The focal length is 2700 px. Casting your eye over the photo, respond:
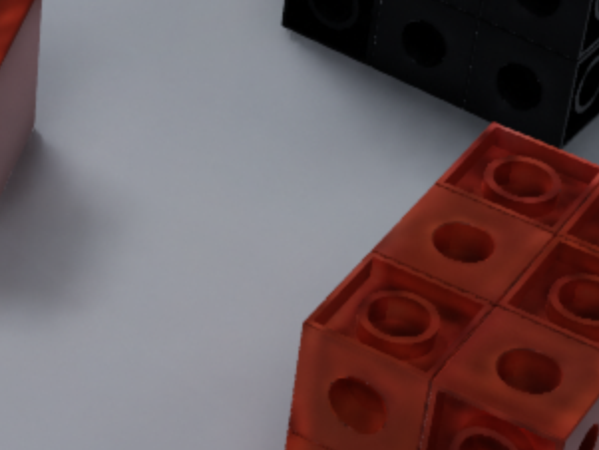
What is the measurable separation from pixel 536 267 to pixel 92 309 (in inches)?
3.04

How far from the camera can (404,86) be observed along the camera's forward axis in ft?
1.536

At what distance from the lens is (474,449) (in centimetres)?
35.7

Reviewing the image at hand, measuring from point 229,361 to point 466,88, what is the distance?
0.081 metres

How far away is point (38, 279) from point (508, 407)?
9.8 centimetres

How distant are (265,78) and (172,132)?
0.024 m

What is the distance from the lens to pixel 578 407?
348mm

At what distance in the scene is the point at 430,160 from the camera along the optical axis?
452 millimetres

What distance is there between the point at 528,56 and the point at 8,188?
0.089 meters

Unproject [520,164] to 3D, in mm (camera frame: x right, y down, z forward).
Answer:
(32, -9, 390)

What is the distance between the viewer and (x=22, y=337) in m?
0.405

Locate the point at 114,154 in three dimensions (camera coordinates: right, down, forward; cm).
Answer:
(-3.0, -1.2, 44.4)

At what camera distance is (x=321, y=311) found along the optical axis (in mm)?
357

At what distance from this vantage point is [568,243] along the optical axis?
0.375 meters

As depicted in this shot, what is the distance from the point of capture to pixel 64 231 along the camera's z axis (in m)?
0.426

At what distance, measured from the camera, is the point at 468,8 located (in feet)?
1.485

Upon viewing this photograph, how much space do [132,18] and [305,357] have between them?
133 millimetres

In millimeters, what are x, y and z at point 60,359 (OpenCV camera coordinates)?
(-36, 20, 402)
